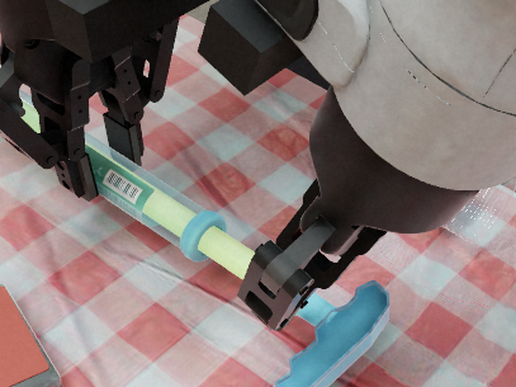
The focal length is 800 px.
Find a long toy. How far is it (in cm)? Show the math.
Position in the image: (150, 196)
Endpoints: (150, 228), (174, 189)
Apparent size = √((174 - 150)² + (228 - 189)²) = 46 px
Physical size ≈ 2.8 cm
Distance from the camera = focal length · physical size / apparent size = 800 · 2.8 / 46 = 48.7 cm
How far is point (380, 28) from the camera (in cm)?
25.2
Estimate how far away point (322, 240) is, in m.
0.337
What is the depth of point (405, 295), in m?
0.513
